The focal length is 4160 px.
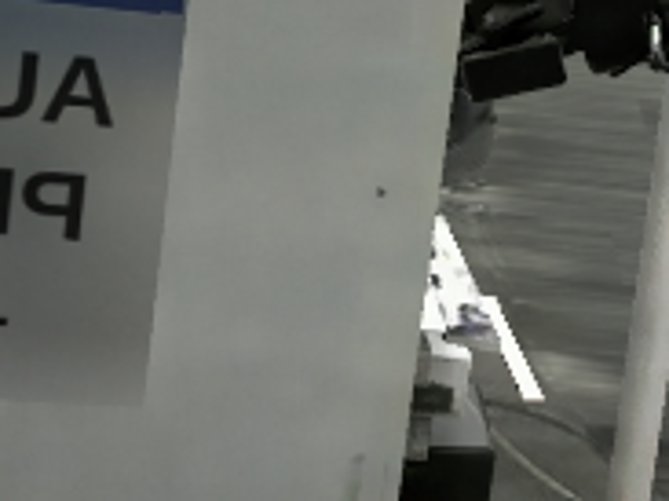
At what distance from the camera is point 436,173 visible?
2.412m

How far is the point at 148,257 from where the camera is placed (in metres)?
1.342

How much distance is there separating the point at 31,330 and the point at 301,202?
1.068 meters

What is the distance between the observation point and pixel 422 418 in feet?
11.513

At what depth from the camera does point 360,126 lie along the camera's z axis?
2.399 meters

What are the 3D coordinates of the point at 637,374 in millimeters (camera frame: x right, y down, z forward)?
(228, 93, 3120)

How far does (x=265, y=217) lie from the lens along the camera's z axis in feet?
7.933

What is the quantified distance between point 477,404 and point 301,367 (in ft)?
3.947

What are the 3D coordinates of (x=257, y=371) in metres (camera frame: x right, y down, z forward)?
(-0.045, 0.071, 2.455)

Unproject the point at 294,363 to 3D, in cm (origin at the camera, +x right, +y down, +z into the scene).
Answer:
(-2.4, 6.7, 245.4)

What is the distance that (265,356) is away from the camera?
2451 millimetres

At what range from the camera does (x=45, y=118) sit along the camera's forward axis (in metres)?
1.323

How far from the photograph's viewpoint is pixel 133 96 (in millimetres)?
1321

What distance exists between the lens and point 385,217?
7.942 feet
